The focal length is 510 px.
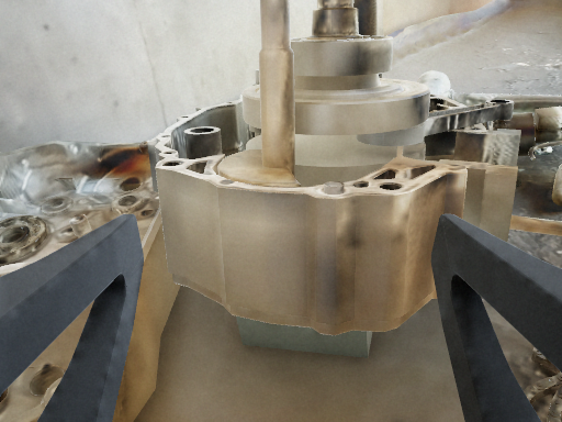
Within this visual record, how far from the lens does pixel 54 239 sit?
0.381 m

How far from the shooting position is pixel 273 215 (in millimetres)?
214

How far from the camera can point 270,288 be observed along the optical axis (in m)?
0.227

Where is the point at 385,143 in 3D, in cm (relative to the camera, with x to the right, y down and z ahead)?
(5.6, -3.6, 27.3)

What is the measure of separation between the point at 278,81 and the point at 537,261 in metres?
0.162

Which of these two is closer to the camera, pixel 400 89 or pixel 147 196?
pixel 400 89

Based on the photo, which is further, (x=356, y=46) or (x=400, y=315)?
(x=356, y=46)

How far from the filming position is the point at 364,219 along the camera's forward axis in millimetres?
207

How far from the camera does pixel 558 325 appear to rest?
0.233 feet

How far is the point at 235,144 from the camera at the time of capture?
0.437m

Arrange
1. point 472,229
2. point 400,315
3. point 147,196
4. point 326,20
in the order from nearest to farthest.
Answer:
1. point 472,229
2. point 400,315
3. point 326,20
4. point 147,196

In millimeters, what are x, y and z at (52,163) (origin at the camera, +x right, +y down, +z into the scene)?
(-194, -40, 433)

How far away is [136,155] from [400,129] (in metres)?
0.266

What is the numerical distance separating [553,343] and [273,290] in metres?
0.161

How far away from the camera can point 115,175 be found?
448 millimetres

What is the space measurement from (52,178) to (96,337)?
14.48 inches

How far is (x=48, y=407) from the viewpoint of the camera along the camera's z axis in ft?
0.319
